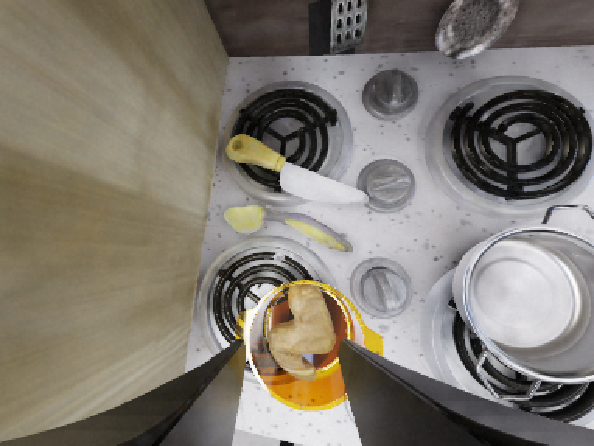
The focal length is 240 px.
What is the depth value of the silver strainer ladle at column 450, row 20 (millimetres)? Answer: The camera is 203 millimetres from the silver strainer ladle at column 450, row 20.
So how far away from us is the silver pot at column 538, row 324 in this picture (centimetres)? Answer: The silver pot at column 538, row 324 sits about 19.6 centimetres away.
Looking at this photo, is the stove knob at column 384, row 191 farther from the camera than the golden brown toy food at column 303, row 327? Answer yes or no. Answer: yes
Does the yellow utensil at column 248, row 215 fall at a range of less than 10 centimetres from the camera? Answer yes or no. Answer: no
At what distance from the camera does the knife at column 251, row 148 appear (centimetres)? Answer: Depth: 21.5 centimetres.
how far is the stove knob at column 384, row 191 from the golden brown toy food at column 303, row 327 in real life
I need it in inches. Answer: That's roughly 5.4 inches.
